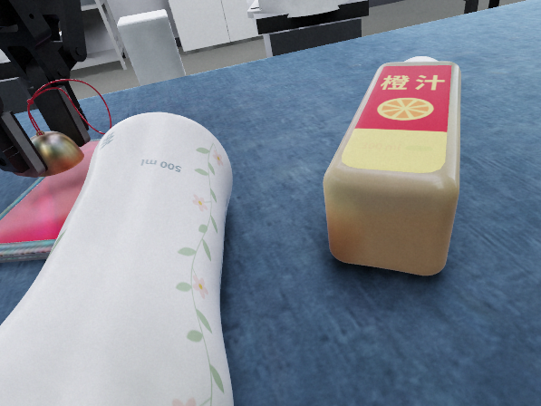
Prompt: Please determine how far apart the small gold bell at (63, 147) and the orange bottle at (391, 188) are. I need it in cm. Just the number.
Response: 19.7

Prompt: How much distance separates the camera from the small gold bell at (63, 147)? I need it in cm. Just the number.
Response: 22.6

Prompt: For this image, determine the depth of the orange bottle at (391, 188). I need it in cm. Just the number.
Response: 11.9

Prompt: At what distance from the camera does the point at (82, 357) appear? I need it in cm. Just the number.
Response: 6.9

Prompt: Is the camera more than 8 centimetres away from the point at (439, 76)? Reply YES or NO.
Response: YES.

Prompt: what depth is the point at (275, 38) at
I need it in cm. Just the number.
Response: 53.8

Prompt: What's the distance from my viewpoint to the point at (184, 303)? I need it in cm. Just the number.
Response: 9.2

